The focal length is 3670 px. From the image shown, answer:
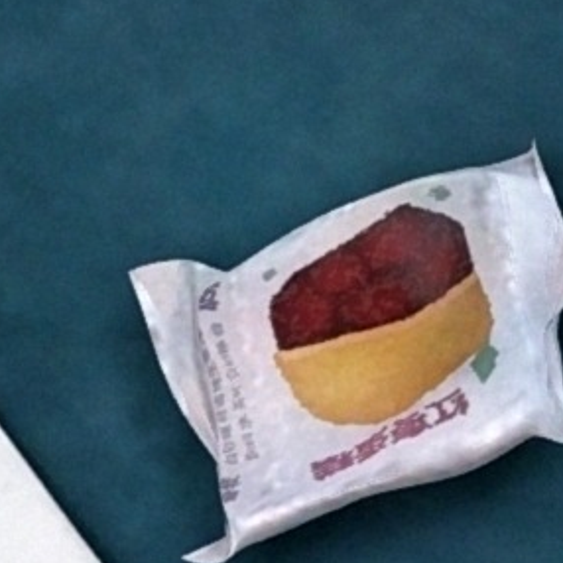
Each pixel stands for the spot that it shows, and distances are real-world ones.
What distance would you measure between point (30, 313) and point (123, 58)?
0.251 feet

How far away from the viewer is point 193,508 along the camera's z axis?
90.2 centimetres

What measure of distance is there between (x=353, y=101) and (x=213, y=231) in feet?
0.16

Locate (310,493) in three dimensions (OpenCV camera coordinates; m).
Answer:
(0.007, 0.049, 0.859)

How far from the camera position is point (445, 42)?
3.077 ft

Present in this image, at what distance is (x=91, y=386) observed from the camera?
3.050ft

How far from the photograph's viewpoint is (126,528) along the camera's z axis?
0.91 metres

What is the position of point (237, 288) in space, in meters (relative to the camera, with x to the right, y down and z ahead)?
(-0.011, 0.002, 0.900)

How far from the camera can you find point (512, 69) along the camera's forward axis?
926 millimetres

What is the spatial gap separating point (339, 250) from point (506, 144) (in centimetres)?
5.6

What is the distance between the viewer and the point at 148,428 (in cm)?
91.7

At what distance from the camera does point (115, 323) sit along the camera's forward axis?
936 millimetres

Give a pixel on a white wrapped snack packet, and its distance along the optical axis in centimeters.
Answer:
(436, 373), 86.4 centimeters

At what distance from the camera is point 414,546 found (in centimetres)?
87.4
